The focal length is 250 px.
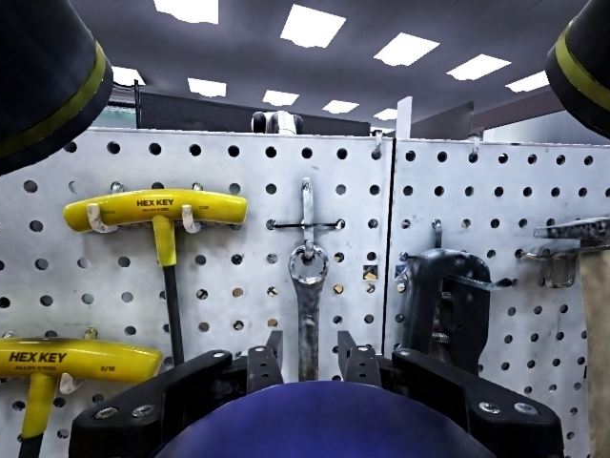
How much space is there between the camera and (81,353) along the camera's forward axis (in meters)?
0.155

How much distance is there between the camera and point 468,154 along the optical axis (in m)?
0.186

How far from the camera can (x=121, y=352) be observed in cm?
15.9

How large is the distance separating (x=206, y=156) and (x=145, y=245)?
0.246ft

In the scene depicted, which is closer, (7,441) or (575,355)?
(7,441)

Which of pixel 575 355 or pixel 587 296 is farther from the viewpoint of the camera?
pixel 575 355

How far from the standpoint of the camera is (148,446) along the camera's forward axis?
6.7 centimetres

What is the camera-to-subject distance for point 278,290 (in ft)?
0.612

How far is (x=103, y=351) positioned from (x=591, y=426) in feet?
1.132

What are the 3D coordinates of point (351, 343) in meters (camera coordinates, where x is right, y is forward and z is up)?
(0.026, 0.139, -0.063)

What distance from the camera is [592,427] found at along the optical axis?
0.591 ft

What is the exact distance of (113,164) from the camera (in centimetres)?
16.2

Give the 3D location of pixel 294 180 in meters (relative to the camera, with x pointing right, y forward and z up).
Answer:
(-0.007, 0.177, 0.035)

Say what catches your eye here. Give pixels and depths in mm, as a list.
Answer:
- large silver wrench (310, 286): 154 mm
- hammer (600, 384): 174 mm

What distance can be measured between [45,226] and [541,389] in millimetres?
417

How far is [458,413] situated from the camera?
3.68 inches

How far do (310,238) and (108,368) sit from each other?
15.1 centimetres

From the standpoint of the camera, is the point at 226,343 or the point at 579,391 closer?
the point at 226,343
